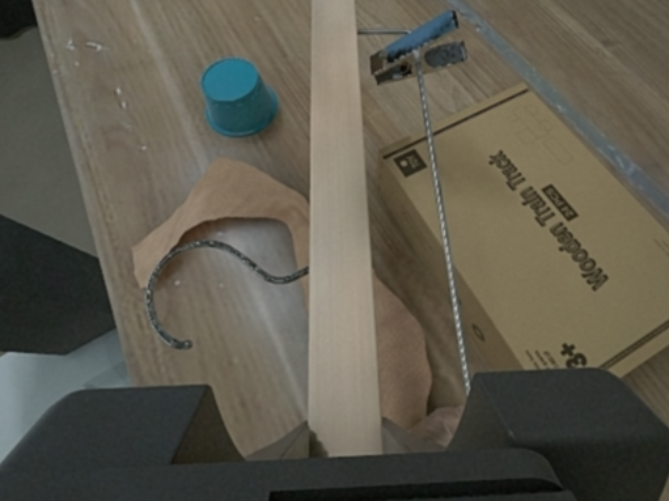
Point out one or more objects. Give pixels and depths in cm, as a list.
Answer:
- blue cup (228, 94): 33.1 cm
- crumpled brown strip (245, 196): 32.5 cm
- long wooden beam (338, 168): 17.5 cm

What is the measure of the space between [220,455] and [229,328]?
26.3 centimetres

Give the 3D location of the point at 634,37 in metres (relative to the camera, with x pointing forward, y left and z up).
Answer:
(0.376, -0.345, 0.246)

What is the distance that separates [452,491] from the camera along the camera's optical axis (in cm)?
3.8

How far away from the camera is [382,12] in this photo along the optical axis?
1.343 ft

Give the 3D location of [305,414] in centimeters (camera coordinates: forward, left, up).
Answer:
(28.6, 2.0, -11.7)

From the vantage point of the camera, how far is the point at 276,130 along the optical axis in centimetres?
36.5

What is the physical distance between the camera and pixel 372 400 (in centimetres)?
14.4

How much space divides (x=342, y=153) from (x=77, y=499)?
159mm

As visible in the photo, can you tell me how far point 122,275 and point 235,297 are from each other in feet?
0.334

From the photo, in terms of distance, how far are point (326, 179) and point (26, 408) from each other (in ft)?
2.987

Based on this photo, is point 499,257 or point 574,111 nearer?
point 499,257

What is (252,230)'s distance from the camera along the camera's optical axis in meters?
0.333

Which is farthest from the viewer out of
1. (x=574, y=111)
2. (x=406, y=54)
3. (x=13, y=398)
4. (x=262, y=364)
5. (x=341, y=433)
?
(x=13, y=398)

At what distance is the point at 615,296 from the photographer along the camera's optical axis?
9.24 inches

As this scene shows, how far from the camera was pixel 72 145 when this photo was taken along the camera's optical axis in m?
0.373

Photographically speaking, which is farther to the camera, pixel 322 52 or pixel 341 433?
pixel 322 52

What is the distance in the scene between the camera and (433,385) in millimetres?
285
